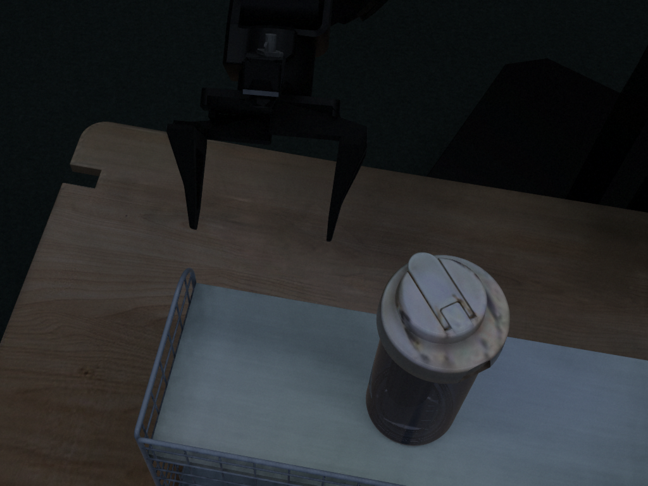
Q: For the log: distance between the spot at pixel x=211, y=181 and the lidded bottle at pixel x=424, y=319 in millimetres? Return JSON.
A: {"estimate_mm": 555}
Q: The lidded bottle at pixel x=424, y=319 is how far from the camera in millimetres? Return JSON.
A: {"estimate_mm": 535}
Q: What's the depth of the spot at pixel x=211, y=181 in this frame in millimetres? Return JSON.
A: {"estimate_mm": 1042}
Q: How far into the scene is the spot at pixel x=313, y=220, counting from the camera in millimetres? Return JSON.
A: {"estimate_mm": 1021}
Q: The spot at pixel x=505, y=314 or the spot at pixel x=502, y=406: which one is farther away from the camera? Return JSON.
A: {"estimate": "spot at pixel x=502, y=406"}
